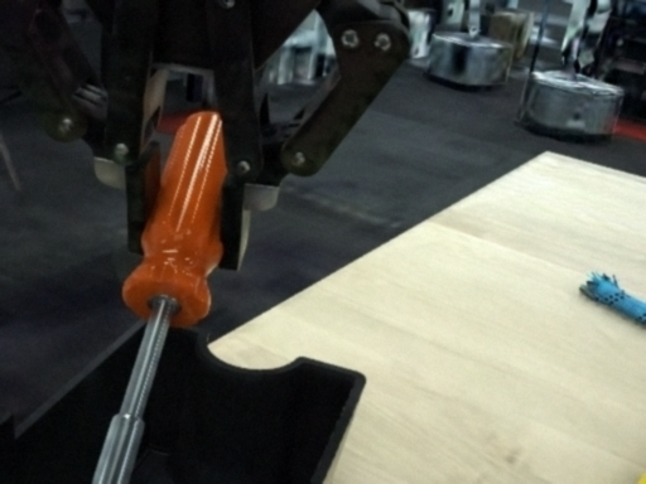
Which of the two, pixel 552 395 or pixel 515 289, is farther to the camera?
pixel 515 289

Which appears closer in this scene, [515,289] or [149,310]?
[149,310]

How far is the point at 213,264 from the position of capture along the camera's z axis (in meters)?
0.277

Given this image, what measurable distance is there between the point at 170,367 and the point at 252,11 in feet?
0.507

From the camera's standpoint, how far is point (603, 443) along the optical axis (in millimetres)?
381

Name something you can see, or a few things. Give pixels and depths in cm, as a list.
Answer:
- orange screwdriver [193, 222]: 26.9 cm
- blue rope [612, 291]: 52.3 cm

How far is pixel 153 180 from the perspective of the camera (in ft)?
0.914

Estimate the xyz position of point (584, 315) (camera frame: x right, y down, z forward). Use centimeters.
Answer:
(17.2, 4.8, 51.0)

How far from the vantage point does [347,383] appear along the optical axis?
30.0cm

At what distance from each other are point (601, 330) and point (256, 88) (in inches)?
13.18

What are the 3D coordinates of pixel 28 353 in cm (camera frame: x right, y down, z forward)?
(-71.2, 27.0, 187.8)

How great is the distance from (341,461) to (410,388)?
2.93 inches

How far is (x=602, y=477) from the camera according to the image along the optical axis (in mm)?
356

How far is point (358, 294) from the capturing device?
494 millimetres

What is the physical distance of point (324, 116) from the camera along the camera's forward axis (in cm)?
24.4

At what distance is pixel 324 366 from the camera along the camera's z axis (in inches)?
11.91

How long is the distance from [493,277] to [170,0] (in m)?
0.369

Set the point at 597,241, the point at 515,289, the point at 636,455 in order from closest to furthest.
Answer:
the point at 636,455 → the point at 515,289 → the point at 597,241
